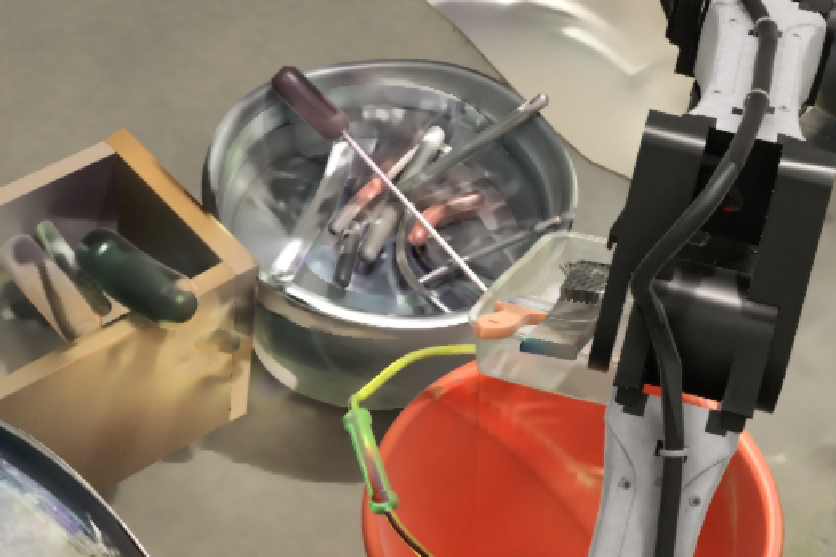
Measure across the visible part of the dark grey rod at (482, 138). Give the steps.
True span ≈ 14.9 cm
Edges: (400, 191), (547, 97)
Span in the image = √((547 - 400)² + (191 - 97)²) = 174 px
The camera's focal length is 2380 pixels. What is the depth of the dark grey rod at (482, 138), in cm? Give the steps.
Depth = focal length × true span / span in the image = 2380 × 14.9 / 174 = 203.8 cm
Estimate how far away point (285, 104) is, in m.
2.010
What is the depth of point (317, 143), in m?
2.045
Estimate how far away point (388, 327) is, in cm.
183.4
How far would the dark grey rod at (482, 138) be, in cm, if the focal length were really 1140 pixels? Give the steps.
Depth = focal length × true span / span in the image = 1140 × 14.9 / 174 = 97.6 cm
